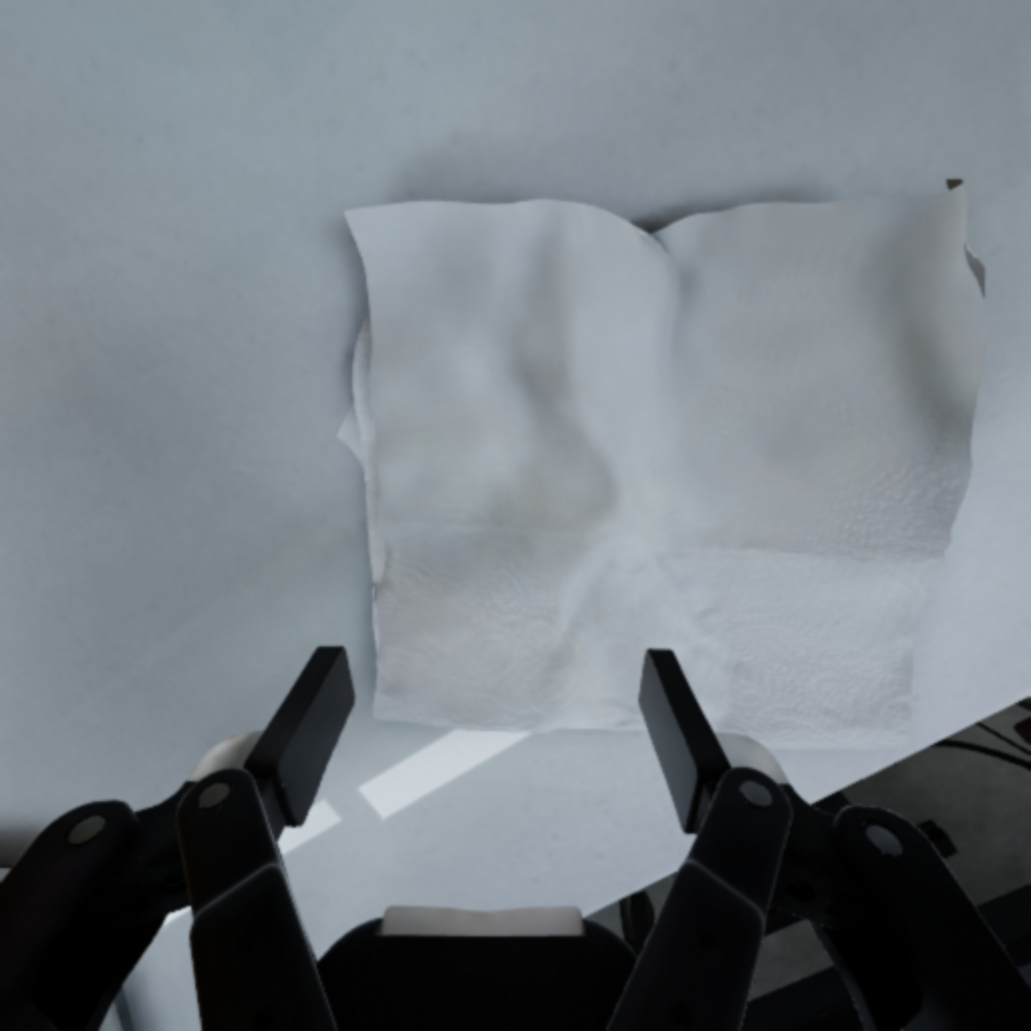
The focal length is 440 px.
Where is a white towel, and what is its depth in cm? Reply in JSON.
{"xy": [548, 349], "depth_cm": 14.9}
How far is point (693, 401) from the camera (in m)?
0.163
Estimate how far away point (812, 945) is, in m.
1.252
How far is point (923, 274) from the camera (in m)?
0.124
